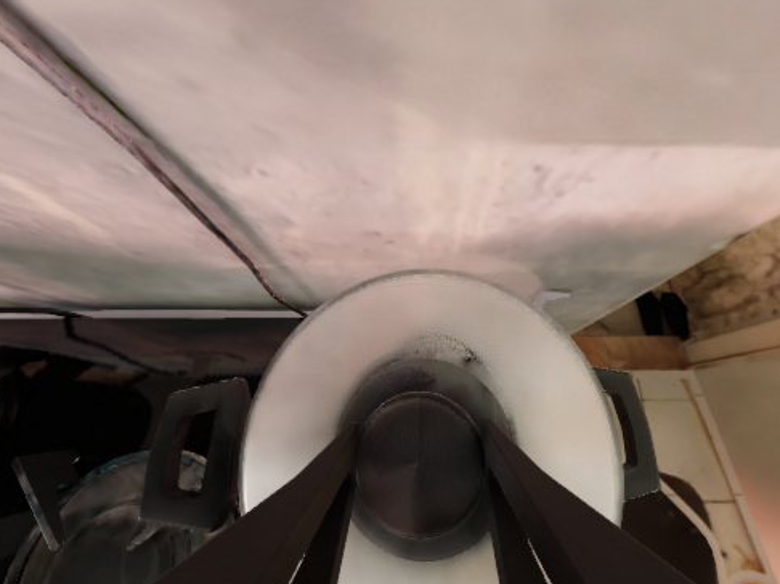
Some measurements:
The lateral shift required before the jaws line up with the burner grate at (x=53, y=464) is 33.9 centimeters left.
Along where the gripper points, the separation between its tips and the burner grate at (x=53, y=464) is 12.8 centimeters.
The lateral move that lines the hand up with the pot at (x=220, y=477) is 11.0 centimeters left.
Only counting the approach direction, the pot at (x=220, y=477) is forward of the fingertip plane by 3.9 centimeters.
In my own camera frame, to point at the pot at (x=220, y=477) I have to go down.
